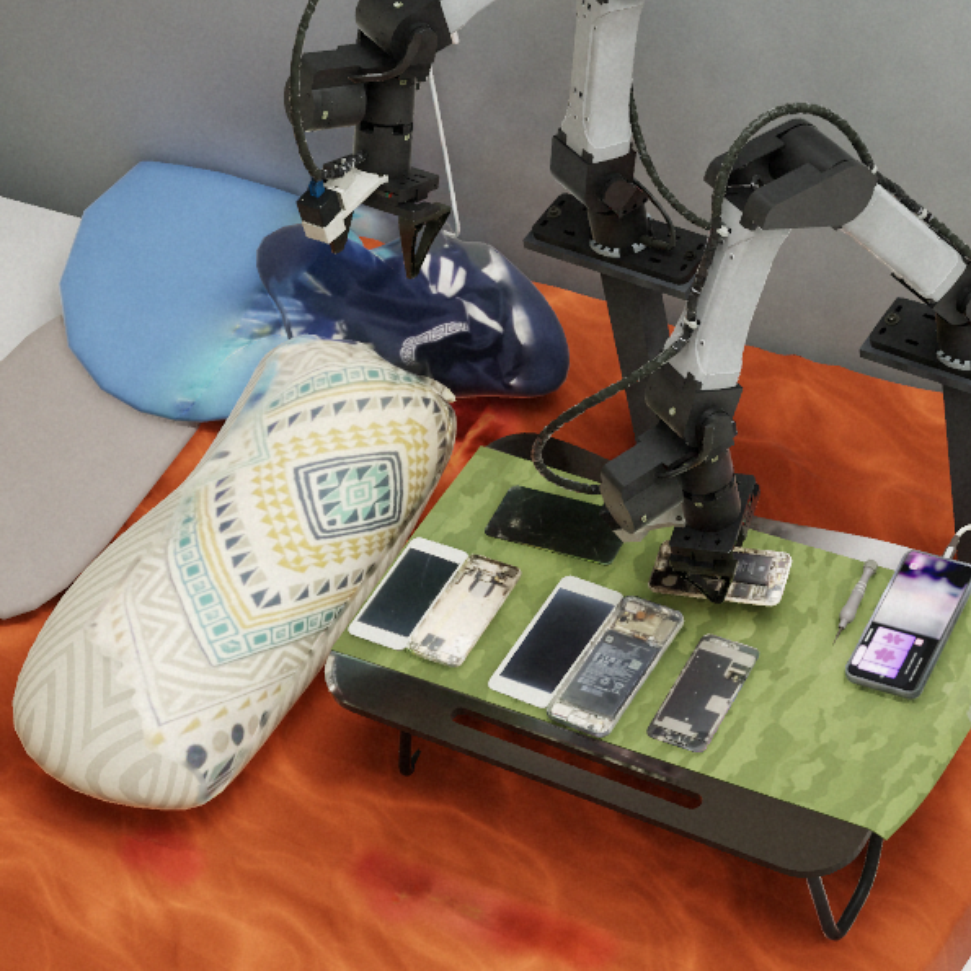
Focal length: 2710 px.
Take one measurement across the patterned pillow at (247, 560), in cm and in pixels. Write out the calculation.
Actual span ~ 61.9 cm
Endpoints: (71, 788), (397, 367)
Span in pixels = sqrt((397 - 71)**2 + (788 - 367)**2) = 532 px
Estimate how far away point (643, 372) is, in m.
2.473
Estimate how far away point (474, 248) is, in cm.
332.3
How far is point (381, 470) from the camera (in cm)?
303.5
